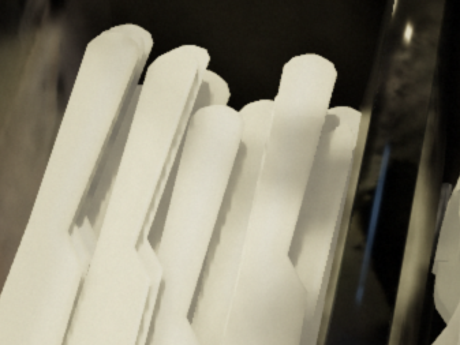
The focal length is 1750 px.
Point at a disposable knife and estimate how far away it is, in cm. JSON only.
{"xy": [268, 340], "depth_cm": 36.2}
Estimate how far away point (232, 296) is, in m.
0.38
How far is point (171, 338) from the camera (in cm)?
36.6
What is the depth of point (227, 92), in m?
0.44
